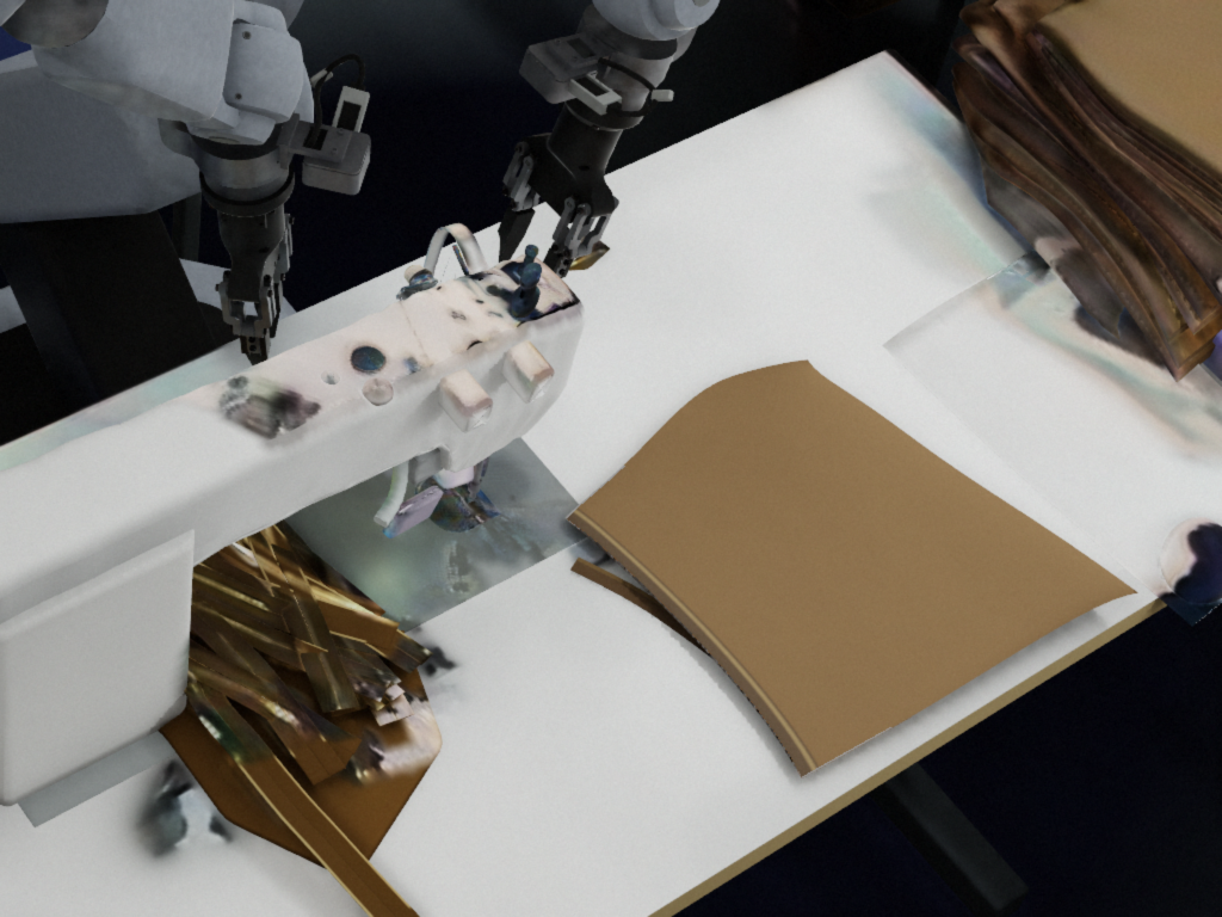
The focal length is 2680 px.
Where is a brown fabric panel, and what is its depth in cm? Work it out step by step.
Location: (757, 515)
Edges: (671, 417), (967, 682)
Size in pixels = sqrt((967 - 671)^2 + (682 - 417)^2) = 397 px
Physical size ≈ 32.8 cm
Distance = focal length * physical size / size in pixels = 2680 * 32.8 / 397 = 221.4 cm
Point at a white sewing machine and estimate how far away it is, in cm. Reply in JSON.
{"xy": [99, 668], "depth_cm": 183.8}
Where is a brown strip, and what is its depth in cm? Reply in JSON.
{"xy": [326, 676], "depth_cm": 196.8}
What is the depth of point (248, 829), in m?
1.904
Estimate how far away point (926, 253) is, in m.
2.367
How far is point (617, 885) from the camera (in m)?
1.925
